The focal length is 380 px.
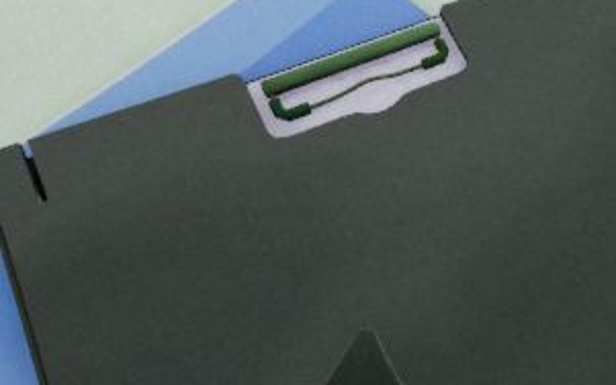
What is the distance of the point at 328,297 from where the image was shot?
0.504ft

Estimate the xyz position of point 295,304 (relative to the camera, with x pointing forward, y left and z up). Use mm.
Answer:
(155, 0, -45)

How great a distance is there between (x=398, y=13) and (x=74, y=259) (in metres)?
0.191

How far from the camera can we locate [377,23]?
0.208 meters

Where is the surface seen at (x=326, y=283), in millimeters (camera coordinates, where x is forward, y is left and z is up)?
(156, -12, -37)

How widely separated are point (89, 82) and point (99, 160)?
8.1 cm

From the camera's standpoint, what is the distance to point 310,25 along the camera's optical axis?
0.703 ft

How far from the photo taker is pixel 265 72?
0.208 m

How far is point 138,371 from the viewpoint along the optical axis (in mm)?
154

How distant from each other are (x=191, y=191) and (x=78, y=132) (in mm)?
52

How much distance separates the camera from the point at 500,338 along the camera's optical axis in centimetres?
13.9

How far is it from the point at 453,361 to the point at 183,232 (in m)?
0.120

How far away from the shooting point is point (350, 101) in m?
0.187

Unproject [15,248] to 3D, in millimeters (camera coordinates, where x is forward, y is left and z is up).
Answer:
(173, 103, -22)

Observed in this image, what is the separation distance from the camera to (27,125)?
23.7 centimetres

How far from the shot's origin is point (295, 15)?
218mm
